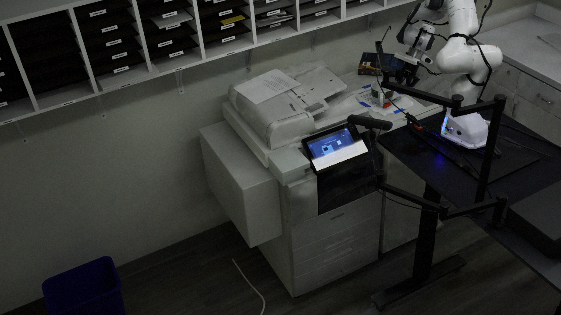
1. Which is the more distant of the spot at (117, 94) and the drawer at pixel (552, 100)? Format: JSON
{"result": "drawer at pixel (552, 100)"}
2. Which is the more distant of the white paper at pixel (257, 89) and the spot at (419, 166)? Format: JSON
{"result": "white paper at pixel (257, 89)"}
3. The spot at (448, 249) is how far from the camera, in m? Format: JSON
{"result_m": 3.46}
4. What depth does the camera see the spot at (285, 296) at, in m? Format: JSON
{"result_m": 3.27}
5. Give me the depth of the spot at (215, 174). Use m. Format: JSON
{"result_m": 3.01}
